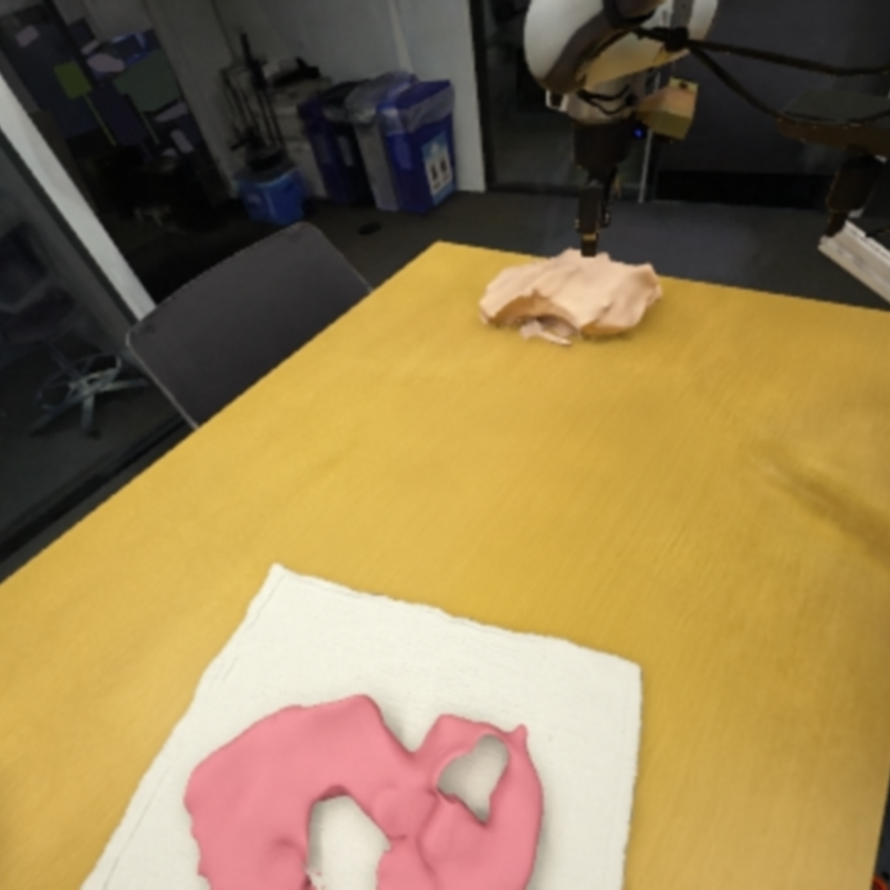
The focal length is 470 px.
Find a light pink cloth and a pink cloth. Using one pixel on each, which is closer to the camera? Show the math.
Light pink cloth: at (582, 300), depth: about 73.2 cm
Pink cloth: at (241, 834), depth: about 39.2 cm
Compare the depths: 39.2 < 73.2
Closer to the camera: pink cloth
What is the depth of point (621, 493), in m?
0.57
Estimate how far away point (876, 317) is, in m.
0.68
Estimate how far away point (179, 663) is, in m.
0.53
